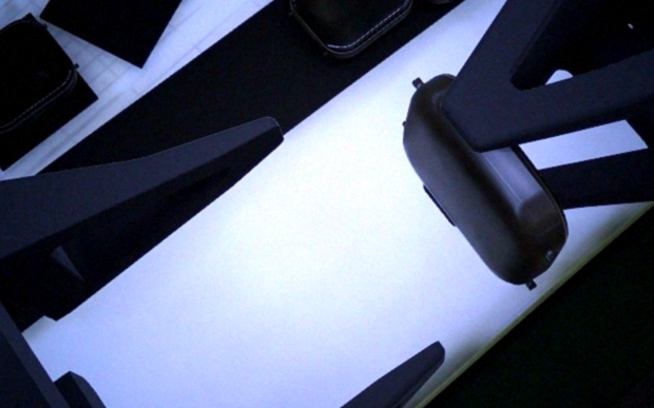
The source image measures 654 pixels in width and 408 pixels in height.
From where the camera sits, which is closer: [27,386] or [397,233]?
[27,386]

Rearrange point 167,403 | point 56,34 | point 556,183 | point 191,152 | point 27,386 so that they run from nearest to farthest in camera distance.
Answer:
point 27,386 → point 191,152 → point 556,183 → point 167,403 → point 56,34

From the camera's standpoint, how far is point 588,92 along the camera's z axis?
0.997 ft

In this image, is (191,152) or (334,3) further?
(334,3)

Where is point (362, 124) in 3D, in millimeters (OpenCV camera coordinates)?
(16, -35, 620)

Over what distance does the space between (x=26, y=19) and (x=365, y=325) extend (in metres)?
0.200

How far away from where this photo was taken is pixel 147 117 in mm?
617

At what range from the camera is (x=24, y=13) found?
2.081 feet

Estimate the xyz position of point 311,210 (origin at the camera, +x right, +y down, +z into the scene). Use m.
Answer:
(-0.007, 0.003, 0.609)

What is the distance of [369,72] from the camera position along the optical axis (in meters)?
0.626

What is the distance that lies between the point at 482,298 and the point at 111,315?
15.8 centimetres

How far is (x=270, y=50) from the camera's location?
62.6 centimetres

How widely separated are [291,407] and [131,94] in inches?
6.15

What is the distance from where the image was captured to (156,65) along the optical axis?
0.627 metres

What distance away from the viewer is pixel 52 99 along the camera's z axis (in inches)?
23.94

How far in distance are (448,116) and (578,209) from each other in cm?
31.3

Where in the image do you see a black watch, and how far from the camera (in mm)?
(530,240), 305 mm

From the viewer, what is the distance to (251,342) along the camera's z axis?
1.949ft
